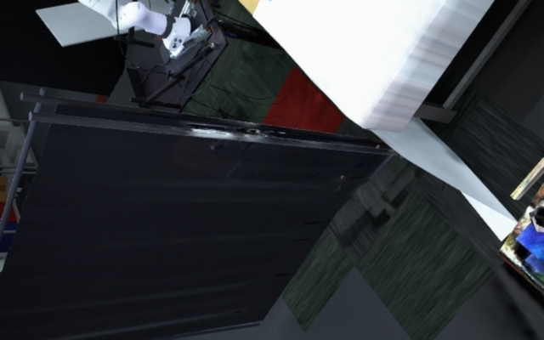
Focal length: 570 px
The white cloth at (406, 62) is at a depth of 2.26 m.
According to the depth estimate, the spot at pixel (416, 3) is 2.23 m from the camera.
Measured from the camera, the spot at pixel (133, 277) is 2.70 m away.
